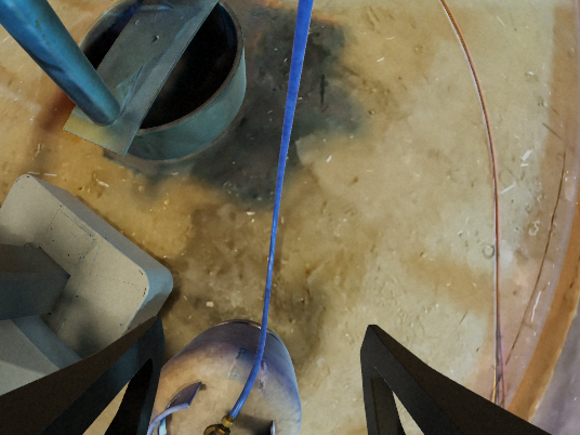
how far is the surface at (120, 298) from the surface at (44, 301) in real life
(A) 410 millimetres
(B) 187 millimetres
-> B
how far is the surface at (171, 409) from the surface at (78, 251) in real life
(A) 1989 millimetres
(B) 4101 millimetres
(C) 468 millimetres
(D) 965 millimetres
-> C
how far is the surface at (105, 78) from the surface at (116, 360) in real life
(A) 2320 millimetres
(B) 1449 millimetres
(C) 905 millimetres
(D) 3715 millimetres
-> C
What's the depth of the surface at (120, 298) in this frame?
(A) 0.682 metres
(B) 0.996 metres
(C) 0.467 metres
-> A
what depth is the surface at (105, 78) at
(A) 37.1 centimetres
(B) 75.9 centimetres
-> B
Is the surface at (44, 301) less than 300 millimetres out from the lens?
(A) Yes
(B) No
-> B
